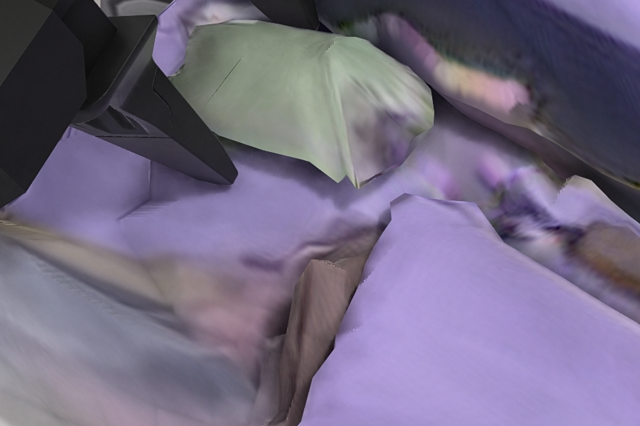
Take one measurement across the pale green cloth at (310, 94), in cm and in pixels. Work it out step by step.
Physical size: about 7.3 cm
Endpoints: (186, 45), (422, 139)
Size in the image = sqrt((422 - 186)^2 + (139 - 45)^2) = 254 px
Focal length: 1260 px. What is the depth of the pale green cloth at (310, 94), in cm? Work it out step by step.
Distance = focal length * physical size / size in the image = 1260 * 7.3 / 254 = 36.2 cm
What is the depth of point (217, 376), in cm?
33.6
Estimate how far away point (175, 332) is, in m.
0.338
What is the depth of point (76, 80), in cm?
26.5
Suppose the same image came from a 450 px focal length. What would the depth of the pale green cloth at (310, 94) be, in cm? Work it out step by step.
Distance = focal length * physical size / size in the image = 450 * 7.3 / 254 = 12.9 cm
